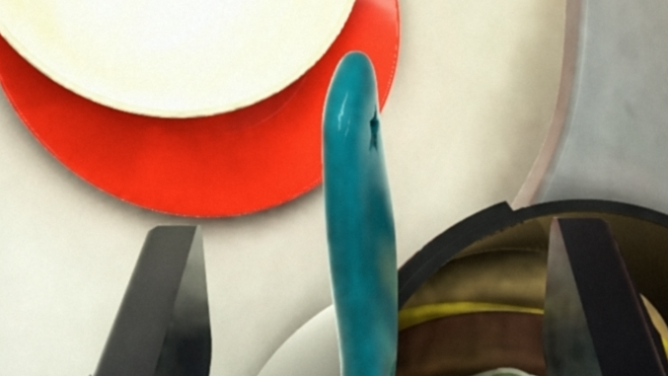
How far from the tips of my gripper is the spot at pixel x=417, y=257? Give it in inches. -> 1.6 inches
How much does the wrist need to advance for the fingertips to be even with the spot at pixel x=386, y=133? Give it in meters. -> 0.126 meters
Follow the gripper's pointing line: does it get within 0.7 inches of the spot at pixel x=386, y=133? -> no
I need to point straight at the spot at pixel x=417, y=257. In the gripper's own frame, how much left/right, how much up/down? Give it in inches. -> right by 0.3 inches / down by 0.7 inches
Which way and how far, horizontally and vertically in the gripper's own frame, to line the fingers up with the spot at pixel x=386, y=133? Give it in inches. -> right by 0.1 inches / down by 1.6 inches
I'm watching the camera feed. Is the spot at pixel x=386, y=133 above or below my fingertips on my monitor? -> above
